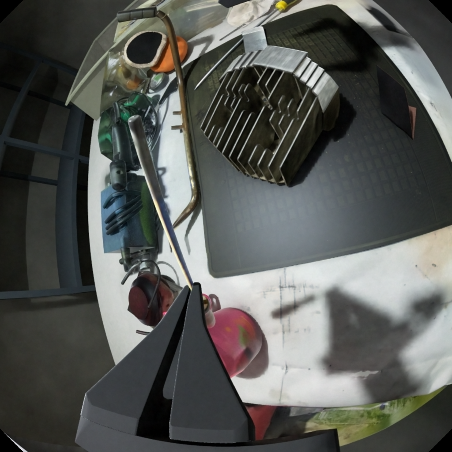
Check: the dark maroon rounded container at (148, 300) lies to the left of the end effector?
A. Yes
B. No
A
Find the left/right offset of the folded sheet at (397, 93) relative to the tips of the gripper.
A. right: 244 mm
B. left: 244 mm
A
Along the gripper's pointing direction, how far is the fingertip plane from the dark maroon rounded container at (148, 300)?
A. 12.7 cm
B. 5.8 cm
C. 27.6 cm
A
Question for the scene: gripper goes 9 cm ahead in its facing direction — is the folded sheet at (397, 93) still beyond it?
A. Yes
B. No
A
